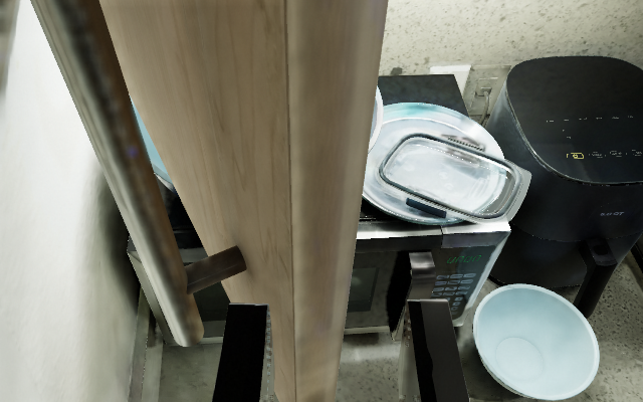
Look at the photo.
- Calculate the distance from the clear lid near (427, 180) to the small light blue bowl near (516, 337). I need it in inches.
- 13.9 inches
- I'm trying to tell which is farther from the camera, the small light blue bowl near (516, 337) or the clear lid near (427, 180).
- the small light blue bowl
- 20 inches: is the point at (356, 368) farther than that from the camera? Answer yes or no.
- yes
